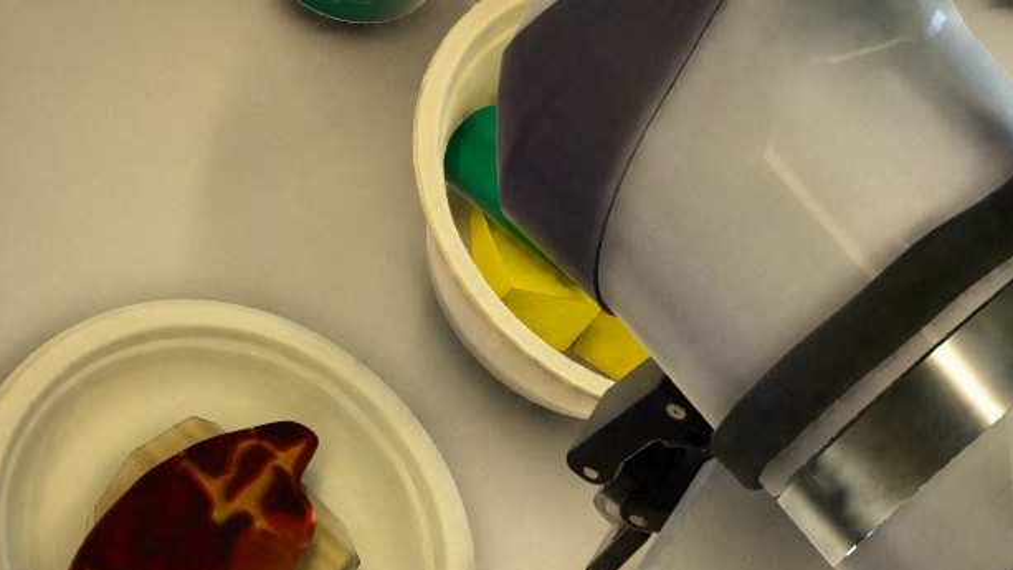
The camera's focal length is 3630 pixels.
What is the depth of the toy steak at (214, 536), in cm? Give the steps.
Real size ≈ 5.4 cm
Endpoints: (114, 503), (295, 564)
Size in pixels = √((295 − 114)² + (564 − 503)²) = 191 px
Distance from the camera = focal length × real size ÷ size in pixels = 3630 × 5.4 ÷ 191 = 102.6 cm
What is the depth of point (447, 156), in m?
1.10
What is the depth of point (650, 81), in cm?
72.5
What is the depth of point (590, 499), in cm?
110.1
